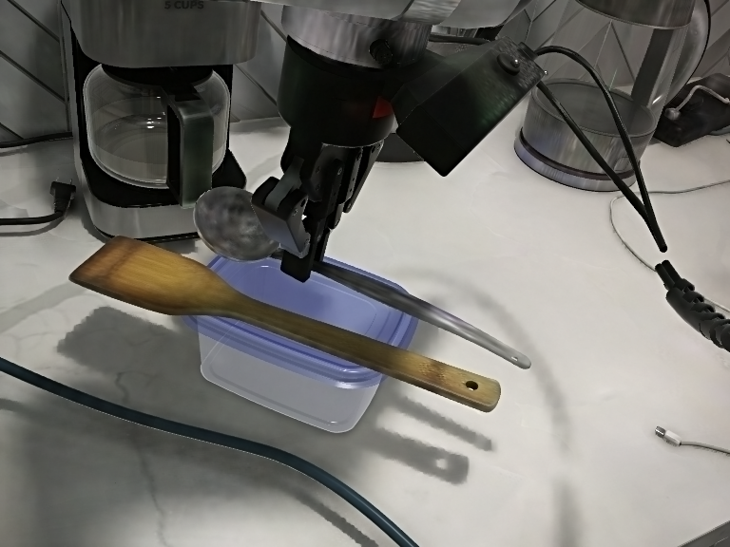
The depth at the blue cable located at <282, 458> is 49cm.
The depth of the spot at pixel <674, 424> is 61cm.
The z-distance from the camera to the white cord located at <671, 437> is 59cm.
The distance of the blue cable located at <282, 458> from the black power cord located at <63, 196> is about 37cm.
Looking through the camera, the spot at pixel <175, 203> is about 67cm away.
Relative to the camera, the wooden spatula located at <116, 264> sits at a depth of 54cm.
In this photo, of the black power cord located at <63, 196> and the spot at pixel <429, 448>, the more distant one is the black power cord located at <63, 196>.
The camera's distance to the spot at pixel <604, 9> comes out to 80cm.
